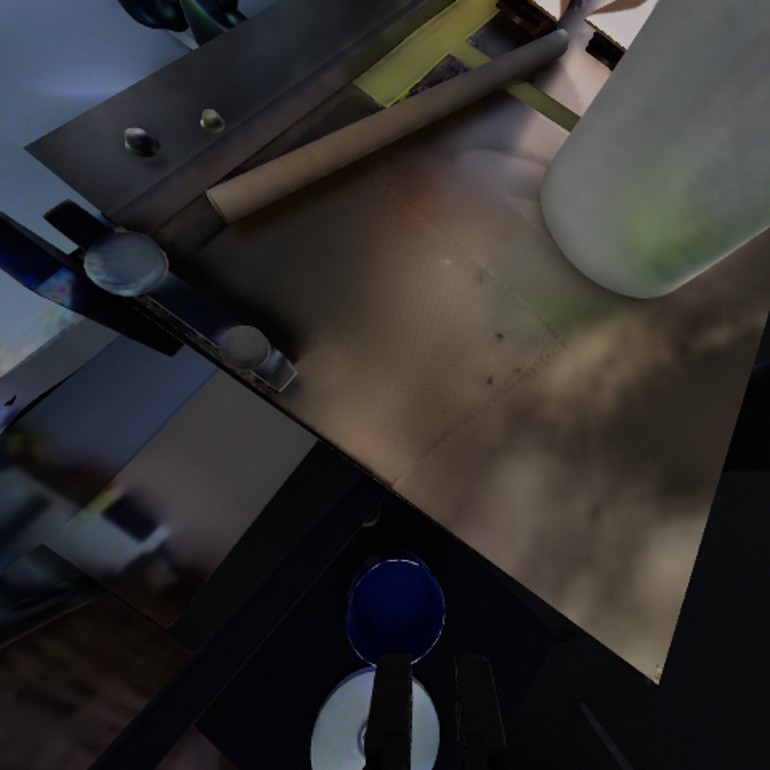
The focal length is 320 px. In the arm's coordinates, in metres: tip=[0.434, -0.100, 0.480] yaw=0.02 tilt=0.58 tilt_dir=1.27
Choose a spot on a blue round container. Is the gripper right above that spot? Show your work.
Blue round container: pixel (400, 605)
Going straight down, the gripper lands at: (373, 505)
Offset right in the picture ≈ 0.041 m
Offset up in the picture ≈ -0.130 m
Picture right, in the arm's axes = (cos(yaw), sin(yaw)) = (cos(0.02), sin(0.02)) = (1.000, 0.020)
Picture up, in the arm's axes = (-sin(yaw), cos(yaw)) = (-0.020, 1.000)
Move = offset right × picture right + offset up × picture up = 0.041 × (1.000, 0.020) + (-0.130) × (-0.020, 1.000) = (0.044, -0.129) m
New position = tip + move = (0.434, -0.100) + (0.044, -0.129) = (0.478, -0.229) m
Distance to move = √(0.044² + (-0.129)²) = 0.136 m
Lined up (within 0.02 m)? 0.136 ≥ 0.02, so no
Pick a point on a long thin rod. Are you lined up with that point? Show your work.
Long thin rod: pixel (392, 127)
Going straight down, the gripper lands at: (373, 505)
Offset right in the picture ≈ -0.015 m (measured in the arm's xy plane; from this camera angle, the point appears right of the landing spot)
Offset up in the picture ≈ 0.209 m
Picture right, in the arm's axes = (cos(yaw), sin(yaw)) = (cos(0.02), sin(0.02)) = (1.000, 0.020)
Picture up, in the arm's axes = (-sin(yaw), cos(yaw)) = (-0.020, 1.000)
Move = offset right × picture right + offset up × picture up = -0.015 × (1.000, 0.020) + 0.209 × (-0.020, 1.000) = (-0.019, 0.209) m
New position = tip + move = (0.434, -0.100) + (-0.019, 0.209) = (0.415, 0.109) m
Distance to move = √((-0.019)² + 0.209²) = 0.210 m
Lined up (within 0.02 m)? 0.210 ≥ 0.02, so no
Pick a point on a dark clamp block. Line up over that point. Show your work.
Dark clamp block: pixel (169, 294)
Going straight down, the gripper lands at: (373, 505)
Offset right in the picture ≈ -0.087 m
Offset up in the picture ≈ 0.106 m
Picture right, in the arm's axes = (cos(yaw), sin(yaw)) = (cos(0.02), sin(0.02)) = (1.000, 0.020)
Picture up, in the arm's axes = (-sin(yaw), cos(yaw)) = (-0.020, 1.000)
Move = offset right × picture right + offset up × picture up = -0.087 × (1.000, 0.020) + 0.106 × (-0.020, 1.000) = (-0.089, 0.104) m
New position = tip + move = (0.434, -0.100) + (-0.089, 0.104) = (0.345, 0.004) m
Distance to move = √((-0.089)² + 0.104²) = 0.137 m
Lined up already (within 0.02 m)? 0.137 ≥ 0.02, so no
